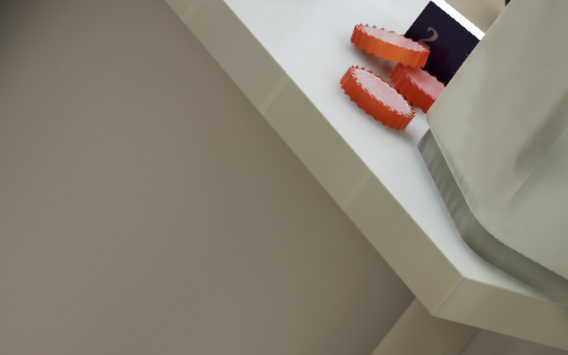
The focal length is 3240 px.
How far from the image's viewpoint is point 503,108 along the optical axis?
47.74 inches

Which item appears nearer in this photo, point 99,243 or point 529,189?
point 529,189

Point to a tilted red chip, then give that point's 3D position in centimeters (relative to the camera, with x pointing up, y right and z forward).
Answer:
[384, 40], at (5.6, 4.1, 131.8)

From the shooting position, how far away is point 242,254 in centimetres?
129.3

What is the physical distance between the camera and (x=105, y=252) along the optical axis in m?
1.340

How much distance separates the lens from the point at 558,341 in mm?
1232

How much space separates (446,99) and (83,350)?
0.645ft

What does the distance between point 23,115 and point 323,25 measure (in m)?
0.144

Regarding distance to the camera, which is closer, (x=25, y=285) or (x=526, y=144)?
(x=526, y=144)

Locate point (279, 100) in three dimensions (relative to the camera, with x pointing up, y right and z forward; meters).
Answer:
(0.029, -0.002, 1.239)

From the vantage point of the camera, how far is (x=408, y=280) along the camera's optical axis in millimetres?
1184

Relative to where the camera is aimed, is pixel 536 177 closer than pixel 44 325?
Yes

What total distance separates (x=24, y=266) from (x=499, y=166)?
25.9 centimetres

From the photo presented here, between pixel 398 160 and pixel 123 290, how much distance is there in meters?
0.153

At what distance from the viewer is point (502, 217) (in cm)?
119.0

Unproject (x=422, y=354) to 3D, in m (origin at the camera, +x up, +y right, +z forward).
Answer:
(-0.067, 0.052, 1.223)

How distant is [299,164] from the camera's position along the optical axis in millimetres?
1283

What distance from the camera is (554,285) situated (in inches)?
47.64
